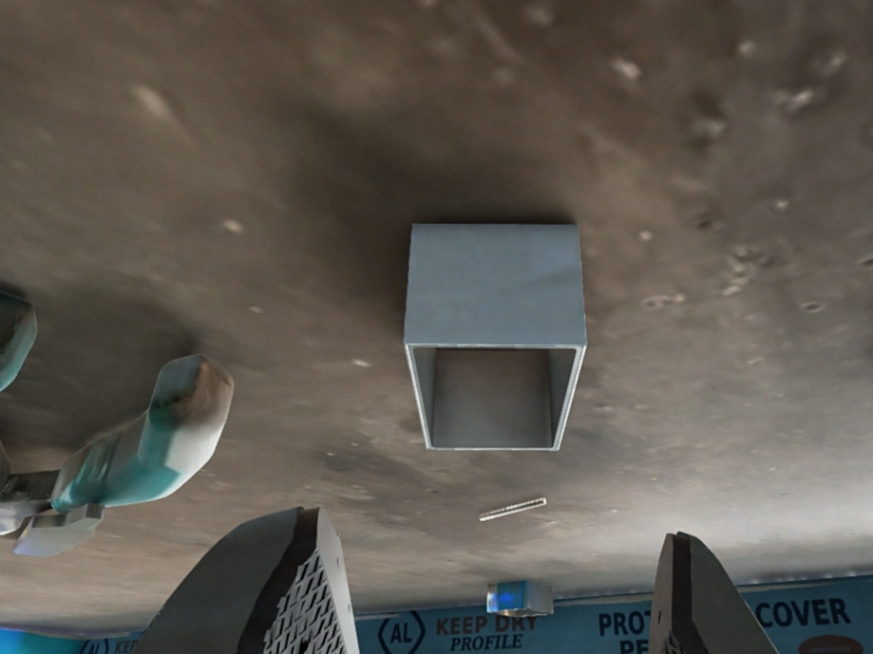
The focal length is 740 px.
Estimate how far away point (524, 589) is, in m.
0.38
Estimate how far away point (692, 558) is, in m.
0.10
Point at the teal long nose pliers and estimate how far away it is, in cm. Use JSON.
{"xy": [167, 438], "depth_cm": 13.9}
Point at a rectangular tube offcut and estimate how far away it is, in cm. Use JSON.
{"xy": [458, 399], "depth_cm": 14.4}
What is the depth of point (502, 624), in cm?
43.3
